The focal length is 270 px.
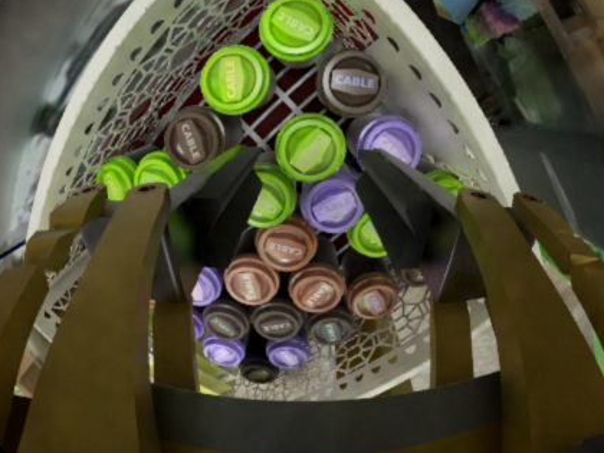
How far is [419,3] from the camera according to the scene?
74.6cm

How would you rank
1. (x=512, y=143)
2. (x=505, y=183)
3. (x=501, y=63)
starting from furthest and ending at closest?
(x=501, y=63)
(x=512, y=143)
(x=505, y=183)

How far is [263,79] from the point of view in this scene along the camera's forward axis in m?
0.163

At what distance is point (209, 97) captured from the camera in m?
0.166

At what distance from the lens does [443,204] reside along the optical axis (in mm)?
59

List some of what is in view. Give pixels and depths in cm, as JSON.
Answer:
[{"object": "purple tube", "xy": [337, 202], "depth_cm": 20.0}, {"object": "green-lidded canister", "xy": [325, 150], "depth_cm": 18.3}, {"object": "copper brown tube", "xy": [284, 255], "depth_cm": 22.1}, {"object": "dark brown tube", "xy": [342, 85], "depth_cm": 16.2}]

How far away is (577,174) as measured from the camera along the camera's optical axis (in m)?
0.355

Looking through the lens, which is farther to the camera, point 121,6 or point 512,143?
point 512,143

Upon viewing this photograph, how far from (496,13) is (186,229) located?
865 mm

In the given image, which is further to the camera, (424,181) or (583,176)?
(583,176)

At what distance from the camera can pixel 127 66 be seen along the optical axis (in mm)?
114

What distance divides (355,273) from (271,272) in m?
0.082

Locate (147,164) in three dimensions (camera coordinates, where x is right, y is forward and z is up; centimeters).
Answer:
(-12.2, 18.7, 4.6)

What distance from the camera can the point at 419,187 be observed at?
0.235 ft

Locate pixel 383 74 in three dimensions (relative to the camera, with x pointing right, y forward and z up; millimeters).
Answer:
(54, 157, 102)

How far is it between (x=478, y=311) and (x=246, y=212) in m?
0.197

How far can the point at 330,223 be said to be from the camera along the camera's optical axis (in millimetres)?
211

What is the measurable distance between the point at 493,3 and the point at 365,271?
800 mm
